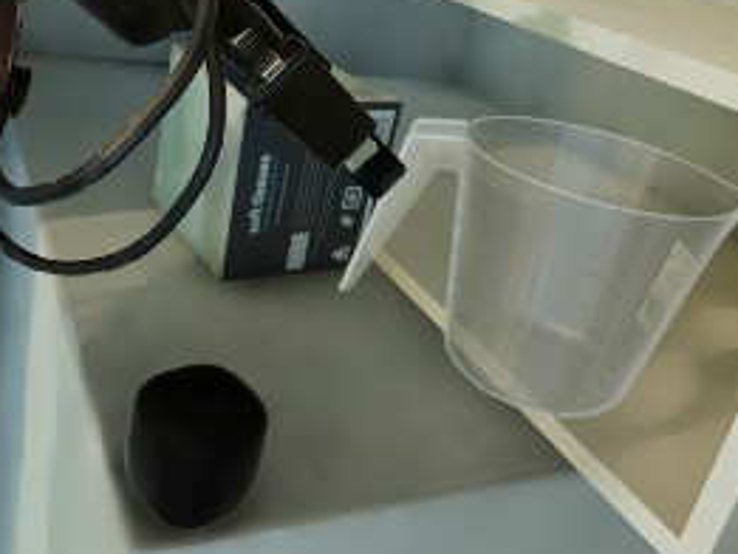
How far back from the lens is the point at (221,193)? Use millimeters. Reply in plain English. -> From the lens, the point at (221,193) is about 472 millimeters away.
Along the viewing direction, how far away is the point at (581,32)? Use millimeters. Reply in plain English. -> The photo places the point at (581,32) at a depth of 381 millimeters.
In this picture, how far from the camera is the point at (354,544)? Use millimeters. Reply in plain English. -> The estimated depth of the point at (354,544) from the camera is 350 millimeters.
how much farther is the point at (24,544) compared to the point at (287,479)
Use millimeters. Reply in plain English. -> From the viewpoint, the point at (24,544) is farther than the point at (287,479) by approximately 222 millimeters.
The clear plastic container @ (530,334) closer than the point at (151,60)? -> yep
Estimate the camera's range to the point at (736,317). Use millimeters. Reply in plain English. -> The point at (736,317) appears at a camera distance of 573 millimeters.
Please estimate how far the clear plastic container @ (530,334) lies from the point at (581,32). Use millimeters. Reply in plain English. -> Between the clear plastic container @ (530,334) and the point at (581,32), the distance is 145 millimeters.
